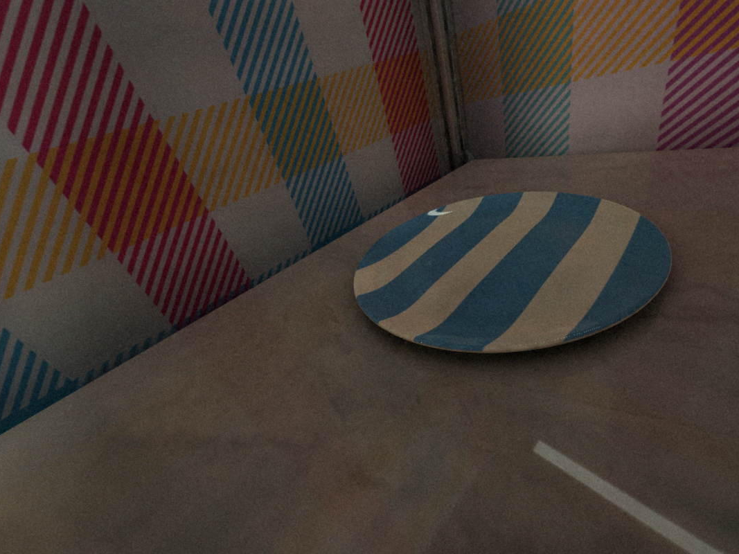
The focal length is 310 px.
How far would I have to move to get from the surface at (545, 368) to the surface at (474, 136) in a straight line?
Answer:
approximately 43.5 cm
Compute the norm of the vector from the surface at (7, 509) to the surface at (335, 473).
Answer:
approximately 18.4 cm
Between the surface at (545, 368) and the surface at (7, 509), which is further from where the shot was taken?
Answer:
the surface at (7, 509)
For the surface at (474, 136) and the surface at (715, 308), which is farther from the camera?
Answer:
the surface at (474, 136)
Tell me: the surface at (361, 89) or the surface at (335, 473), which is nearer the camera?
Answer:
the surface at (335, 473)
